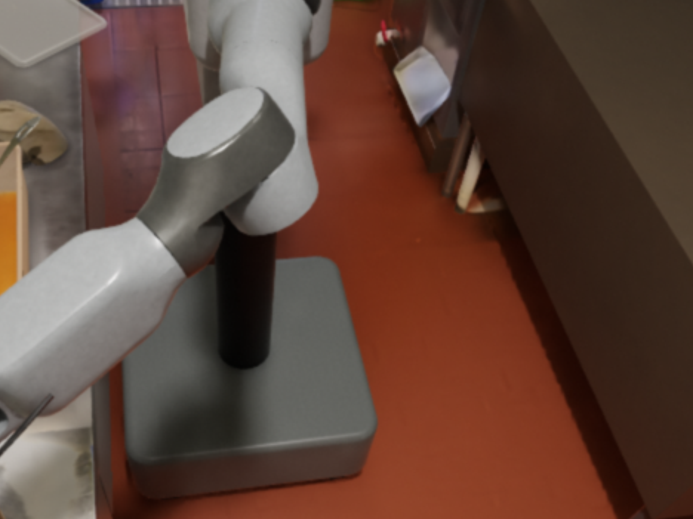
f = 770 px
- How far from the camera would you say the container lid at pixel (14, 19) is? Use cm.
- 174 cm
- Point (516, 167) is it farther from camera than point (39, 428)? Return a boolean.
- True
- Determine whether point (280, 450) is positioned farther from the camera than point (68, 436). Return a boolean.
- True
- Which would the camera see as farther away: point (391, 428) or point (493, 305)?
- Point (493, 305)
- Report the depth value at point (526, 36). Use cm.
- 204 cm
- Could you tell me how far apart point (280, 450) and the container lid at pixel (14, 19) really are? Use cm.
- 115 cm
